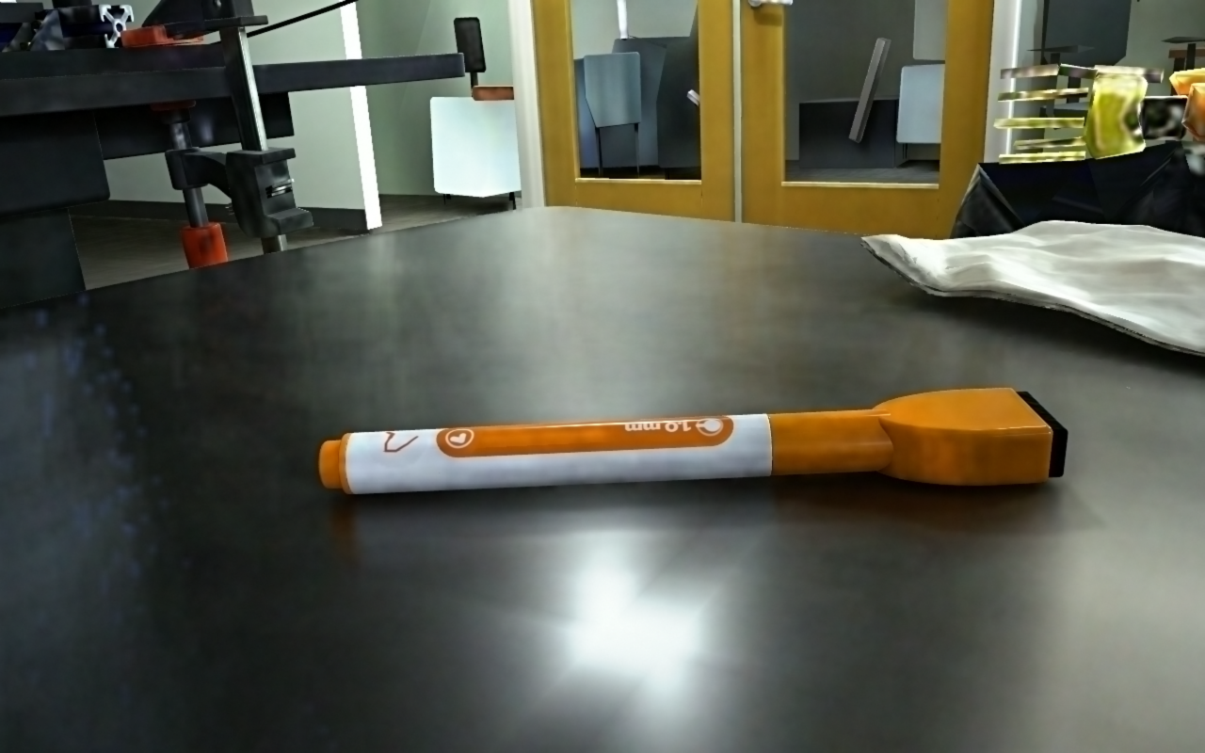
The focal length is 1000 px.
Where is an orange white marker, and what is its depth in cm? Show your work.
Position in the image: (576, 447)
Edge pixels: (318, 464), (771, 444)
Span in the image = sqrt((771 - 318)^2 + (464 - 444)^2) = 453 px
Actual span: about 7.5 cm
Depth = focal length * actual span / span in the image = 1000 * 7.5 / 453 = 16.6 cm
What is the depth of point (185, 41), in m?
0.54
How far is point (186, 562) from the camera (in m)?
0.15
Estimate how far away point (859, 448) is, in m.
0.16
